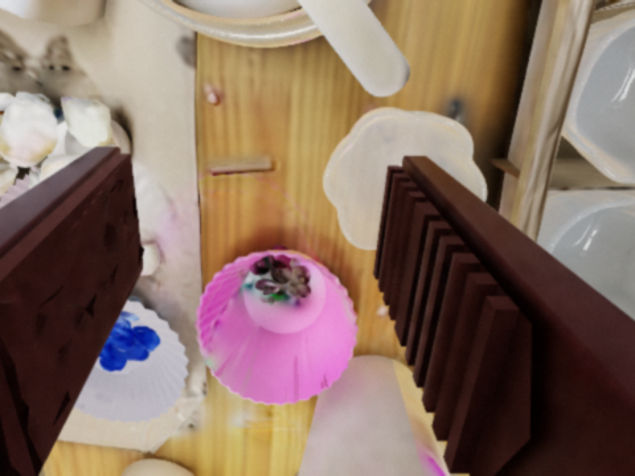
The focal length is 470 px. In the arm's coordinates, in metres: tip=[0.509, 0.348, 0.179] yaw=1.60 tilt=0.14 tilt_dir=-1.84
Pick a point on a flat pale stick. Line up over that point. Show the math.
Flat pale stick: at (364, 35)
Going straight down, the gripper lands at: (309, 107)
Offset right in the image ≈ 0.017 m
Offset up in the image ≈ 0.030 m
Image right, in the arm's axes = (cos(yaw), sin(yaw)) = (cos(1.60), sin(1.60)) = (-0.029, 1.000)
Image up, in the arm's axes = (-sin(yaw), cos(yaw)) = (-1.000, -0.029)
Move = offset right × image right + offset up × image up = 0.017 × (-0.029, 1.000) + 0.030 × (-1.000, -0.029) = (-0.030, 0.016) m
Goal = tip + move = (0.509, 0.348) + (-0.030, 0.016) = (0.479, 0.364) m
Length of the move = √((-0.030)² + 0.016²) = 0.034 m
Already lined up (within 0.02 m)? 0.034 ≥ 0.02, so no
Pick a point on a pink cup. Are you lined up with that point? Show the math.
Pink cup: at (281, 353)
Going straight down, the gripper lands at: (309, 107)
Offset right in the image ≈ -0.007 m
Offset up in the image ≈ -0.122 m
Image right, in the arm's axes = (cos(yaw), sin(yaw)) = (cos(1.60), sin(1.60)) = (-0.029, 1.000)
Image up, in the arm's axes = (-sin(yaw), cos(yaw)) = (-1.000, -0.029)
Move = offset right × image right + offset up × image up = -0.007 × (-0.029, 1.000) + (-0.122) × (-1.000, -0.029) = (0.122, -0.003) m
Goal = tip + move = (0.509, 0.348) + (0.122, -0.003) = (0.631, 0.345) m
Length of the move = √(0.122² + (-0.003)²) = 0.122 m
Lined up (within 0.02 m)? 0.122 ≥ 0.02, so no
